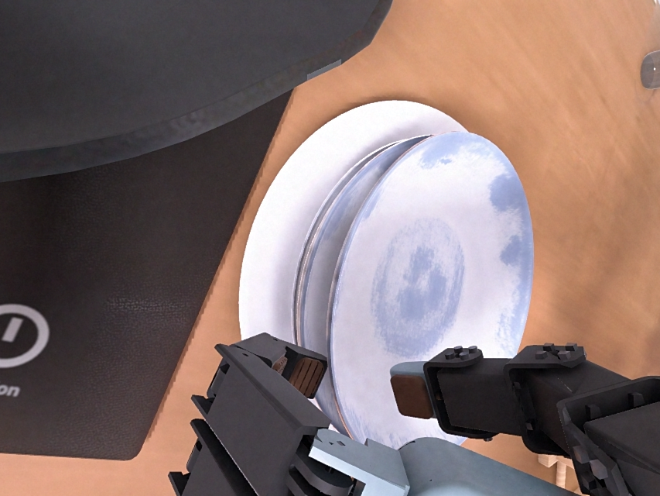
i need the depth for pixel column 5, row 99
0.104 m
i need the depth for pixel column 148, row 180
0.204 m
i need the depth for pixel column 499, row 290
0.315 m
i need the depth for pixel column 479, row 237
0.299 m
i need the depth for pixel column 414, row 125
0.282 m
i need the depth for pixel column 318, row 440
0.094 m
